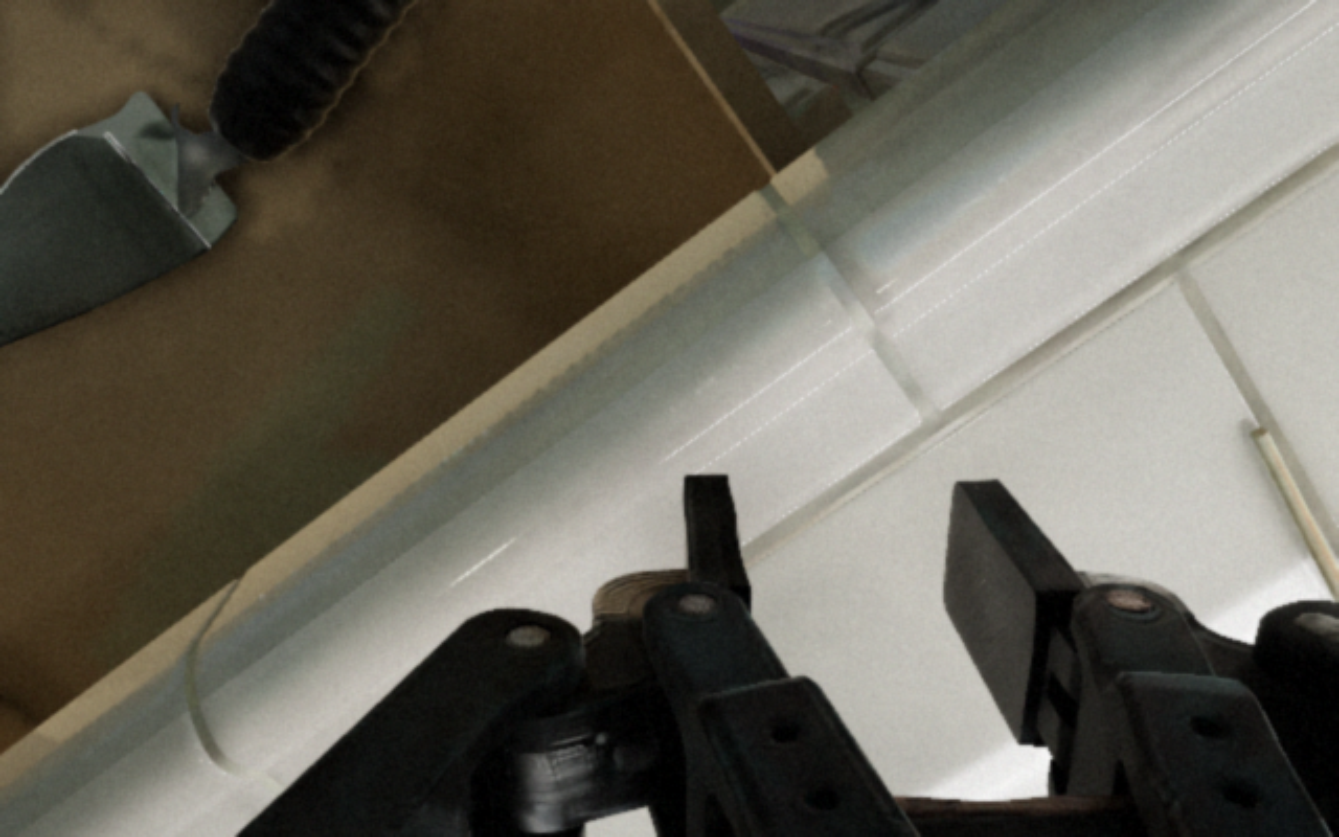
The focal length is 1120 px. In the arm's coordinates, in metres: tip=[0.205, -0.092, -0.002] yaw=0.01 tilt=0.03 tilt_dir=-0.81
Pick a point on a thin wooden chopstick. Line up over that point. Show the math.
Thin wooden chopstick: at (1291, 492)
Going straight down, the gripper lands at: (799, 443)
Offset right in the picture ≈ 0.093 m
Offset up in the picture ≈ -0.011 m
Picture right, in the arm's axes = (cos(yaw), sin(yaw)) = (cos(0.01), sin(0.01)) = (1.000, 0.010)
Picture up, in the arm's axes = (-sin(yaw), cos(yaw)) = (-0.010, 1.000)
Move = offset right × picture right + offset up × picture up = 0.093 × (1.000, 0.010) + (-0.011) × (-0.010, 1.000) = (0.093, -0.010) m
New position = tip + move = (0.205, -0.092) + (0.093, -0.010) = (0.298, -0.102) m
Distance to move = √(0.093² + (-0.010)²) = 0.094 m
Already lined up (within 0.02 m)? 0.094 ≥ 0.02, so no
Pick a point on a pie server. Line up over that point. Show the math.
Pie server: at (55, 231)
Going straight down, the gripper lands at: (799, 443)
Offset right in the picture ≈ -0.204 m
Offset up in the picture ≈ 0.010 m
Picture right, in the arm's axes = (cos(yaw), sin(yaw)) = (cos(0.01), sin(0.01)) = (1.000, 0.010)
Picture up, in the arm's axes = (-sin(yaw), cos(yaw)) = (-0.010, 1.000)
Move = offset right × picture right + offset up × picture up = -0.204 × (1.000, 0.010) + 0.010 × (-0.010, 1.000) = (-0.204, 0.008) m
New position = tip + move = (0.205, -0.092) + (-0.204, 0.008) = (0.001, -0.084) m
Distance to move = √((-0.204)² + 0.008²) = 0.204 m
Already lined up (within 0.02 m)? 0.204 ≥ 0.02, so no
